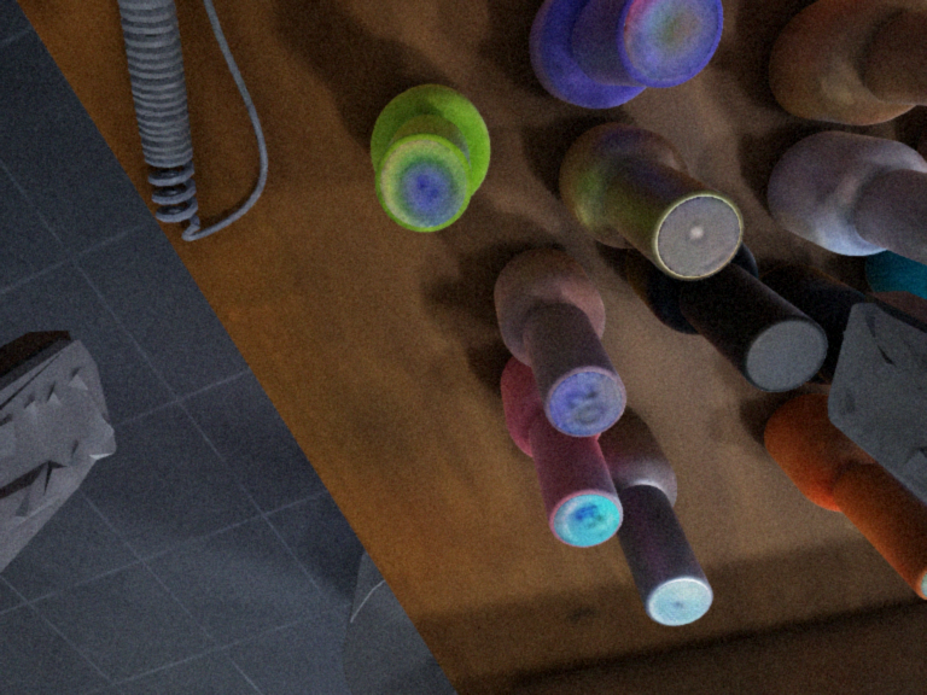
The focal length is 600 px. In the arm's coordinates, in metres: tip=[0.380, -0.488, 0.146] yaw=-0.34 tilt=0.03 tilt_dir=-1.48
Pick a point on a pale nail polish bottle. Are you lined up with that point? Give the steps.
Pale nail polish bottle: pixel (827, 203)
Where the gripper would land: (456, 203)
Offset right in the picture: about 0.098 m
Offset up in the picture: about -0.005 m
Picture right, in the arm's axes = (cos(yaw), sin(yaw)) = (cos(-0.34), sin(-0.34)) = (0.943, -0.333)
Picture up, in the arm's axes = (-sin(yaw), cos(yaw)) = (0.333, 0.943)
Move = offset right * picture right + offset up * picture up = 0.098 * (0.943, -0.333) + (-0.005) * (0.333, 0.943) = (0.091, -0.037) m
New position = tip + move = (0.380, -0.488) + (0.091, -0.037) = (0.471, -0.525) m
Length of the move = sqrt(0.091^2 + (-0.037)^2) = 0.098 m
Lined up (within 0.02 m)? 0.098 >= 0.02, so no
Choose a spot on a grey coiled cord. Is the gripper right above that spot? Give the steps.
Grey coiled cord: pixel (150, 48)
Where the gripper would land: (456, 203)
Offset right in the picture: about -0.071 m
Offset up in the picture: about 0.041 m
Picture right, in the arm's axes = (cos(yaw), sin(yaw)) = (cos(-0.34), sin(-0.34)) = (0.943, -0.333)
Picture up, in the arm's axes = (-sin(yaw), cos(yaw)) = (0.333, 0.943)
Move = offset right * picture right + offset up * picture up = -0.071 * (0.943, -0.333) + 0.041 * (0.333, 0.943) = (-0.053, 0.062) m
New position = tip + move = (0.380, -0.488) + (-0.053, 0.062) = (0.327, -0.426) m
Length of the move = sqrt((-0.053)^2 + 0.062^2) = 0.082 m
Lined up (within 0.02 m)? 0.082 >= 0.02, so no
